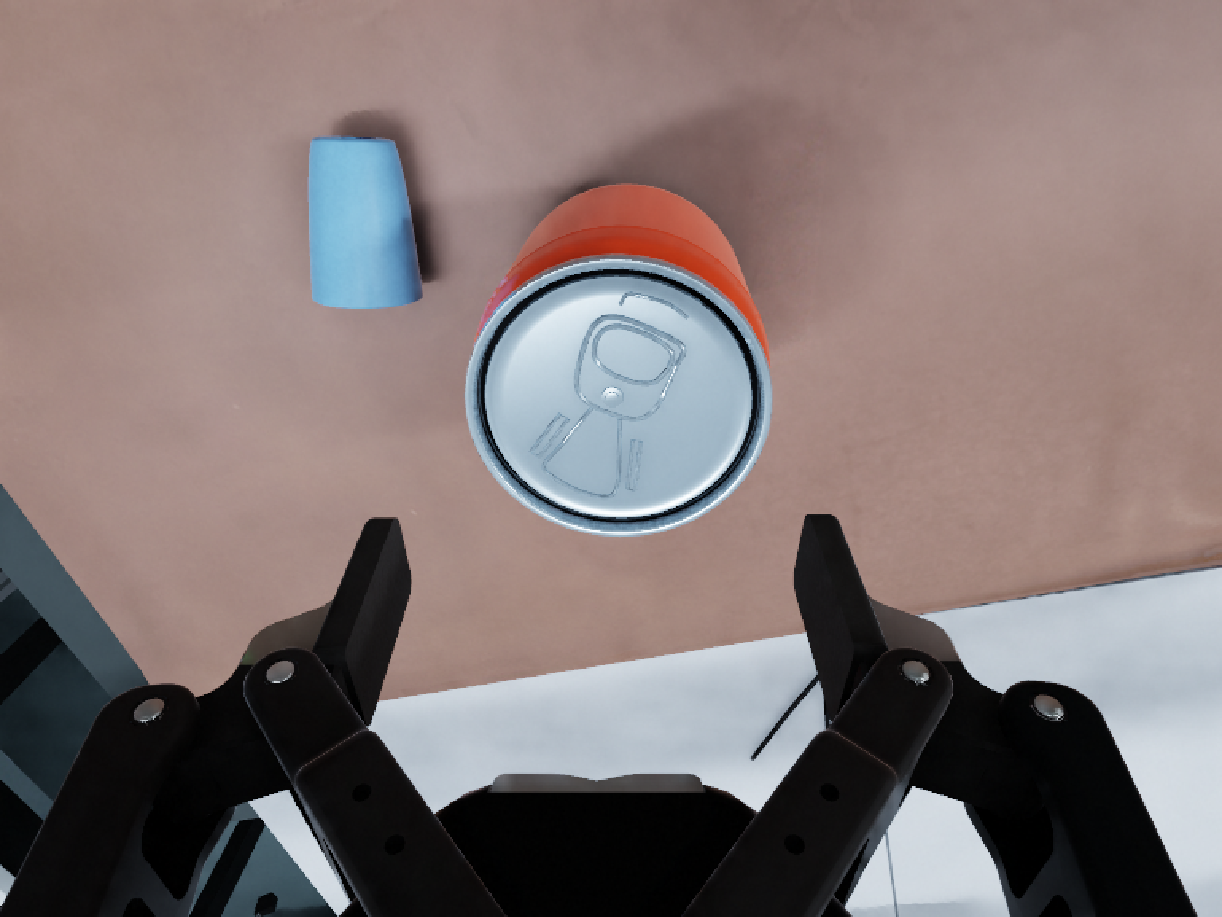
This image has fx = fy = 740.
**The large orange can is bigger or the blue cup is bigger? Reply in plain English.**
That's the large orange can.

**Which sits closer to the camera, the large orange can or the blue cup, in this frame? Reply in plain English.**
Should be the large orange can.

**What is the distance between the large orange can at (x=614, y=355) and the blue cup at (x=379, y=255), measured point to point? Reply in plain English.**
It's about 21.8 centimetres.

